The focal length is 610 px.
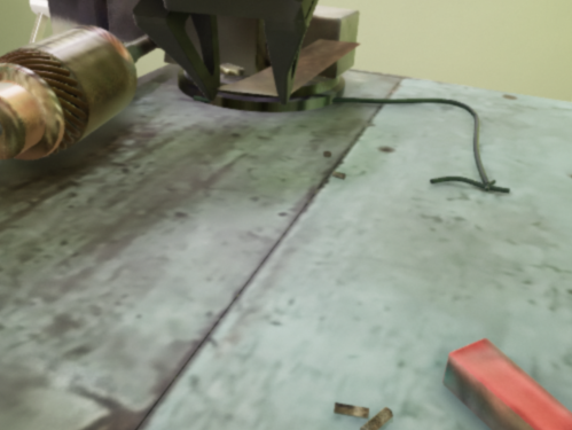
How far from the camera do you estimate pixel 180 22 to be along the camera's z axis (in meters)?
0.310

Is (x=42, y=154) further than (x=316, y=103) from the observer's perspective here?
No

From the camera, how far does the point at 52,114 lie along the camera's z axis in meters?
0.368

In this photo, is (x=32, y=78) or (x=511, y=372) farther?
(x=32, y=78)

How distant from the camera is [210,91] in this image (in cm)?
35.9

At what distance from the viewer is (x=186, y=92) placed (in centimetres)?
54.1

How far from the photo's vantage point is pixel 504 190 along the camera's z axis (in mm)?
395

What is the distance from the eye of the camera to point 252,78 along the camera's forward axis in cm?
41.7

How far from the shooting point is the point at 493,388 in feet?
0.706

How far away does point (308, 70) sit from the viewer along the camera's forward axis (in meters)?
0.425

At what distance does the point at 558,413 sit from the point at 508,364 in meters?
0.026

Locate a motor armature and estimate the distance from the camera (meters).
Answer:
[31, 111], 0.357 meters

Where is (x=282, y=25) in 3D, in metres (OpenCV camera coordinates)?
(-0.002, -0.089, 0.285)

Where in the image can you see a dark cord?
(477, 158)

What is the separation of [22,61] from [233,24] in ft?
0.671

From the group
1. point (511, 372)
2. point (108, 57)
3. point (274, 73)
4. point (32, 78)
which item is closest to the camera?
point (511, 372)

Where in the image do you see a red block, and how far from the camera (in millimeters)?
(502,380), 219 millimeters

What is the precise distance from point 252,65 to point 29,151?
0.216 m

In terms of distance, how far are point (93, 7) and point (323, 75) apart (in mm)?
239

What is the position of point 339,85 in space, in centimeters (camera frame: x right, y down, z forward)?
(5.0, -12.0, 56.1)
